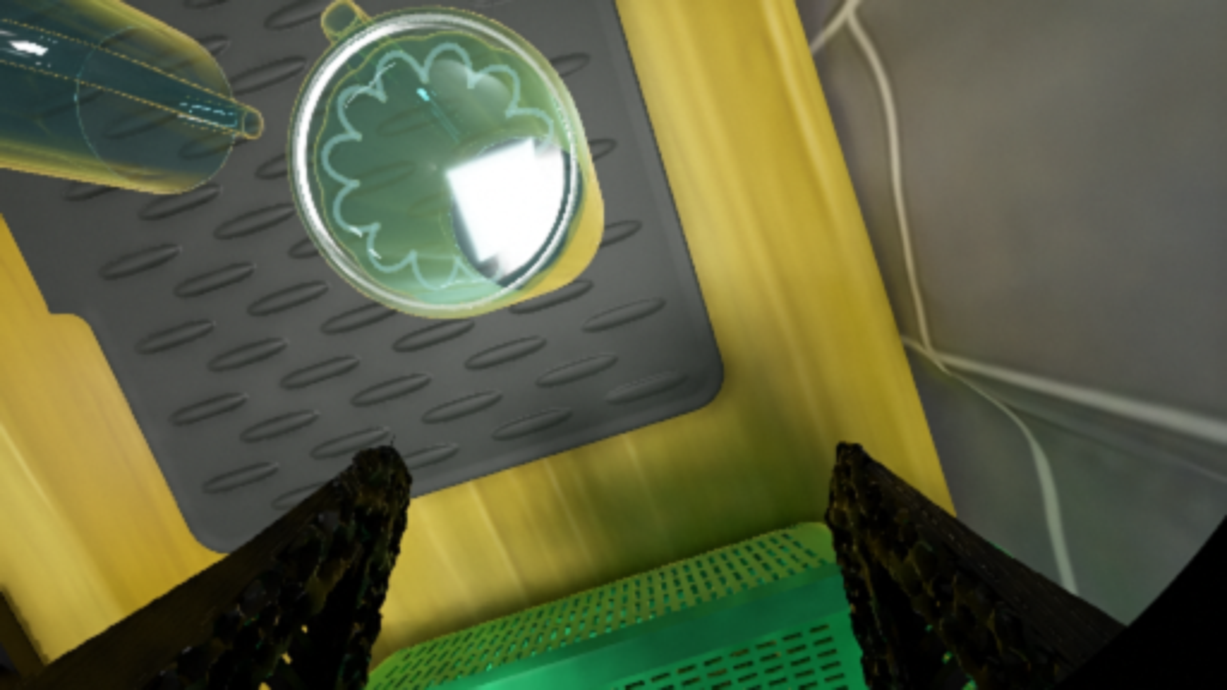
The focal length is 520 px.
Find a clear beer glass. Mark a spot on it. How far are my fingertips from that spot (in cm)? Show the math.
Where the fingertips would meet: at (615, 465), depth ≈ 11.0 cm
Clear beer glass: at (439, 125), depth ≈ 12.3 cm
Forward = object depth − fingertip depth = 12.3 − 11.0 = 1.3 cm
Right of the fingertips ≈ -4.1 cm
Down from the fingertips ≈ -7.7 cm
Straight-line distance = √(forward² + right² + down²) = √(1.3² + (-4.1)² + (-7.7)²) = 8.8 cm
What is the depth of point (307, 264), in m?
0.26
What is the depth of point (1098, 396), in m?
0.14
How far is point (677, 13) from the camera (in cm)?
24.8
